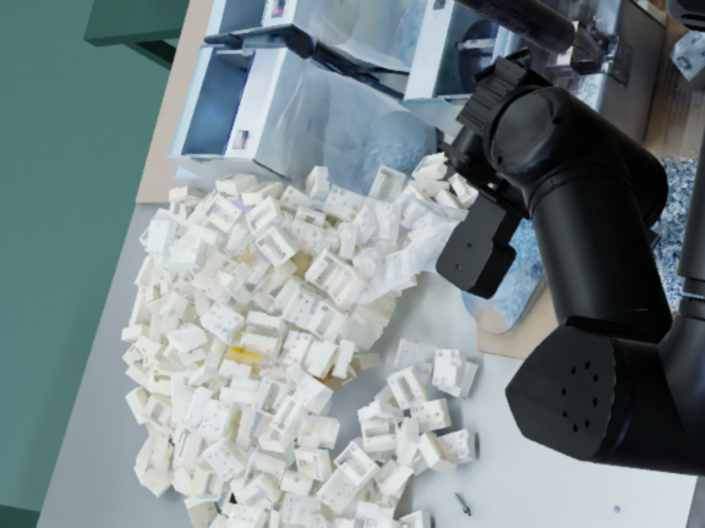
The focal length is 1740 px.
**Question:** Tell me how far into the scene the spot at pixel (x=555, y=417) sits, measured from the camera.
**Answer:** About 1.07 metres

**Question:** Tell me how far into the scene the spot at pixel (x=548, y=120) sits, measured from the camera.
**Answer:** About 1.21 metres

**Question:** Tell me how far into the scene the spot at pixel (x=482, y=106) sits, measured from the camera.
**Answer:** About 1.31 metres

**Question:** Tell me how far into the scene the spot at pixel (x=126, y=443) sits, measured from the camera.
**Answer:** About 1.94 metres

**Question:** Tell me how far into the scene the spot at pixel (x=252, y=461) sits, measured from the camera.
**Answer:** About 1.67 metres

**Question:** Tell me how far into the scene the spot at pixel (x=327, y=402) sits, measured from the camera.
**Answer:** About 1.69 metres

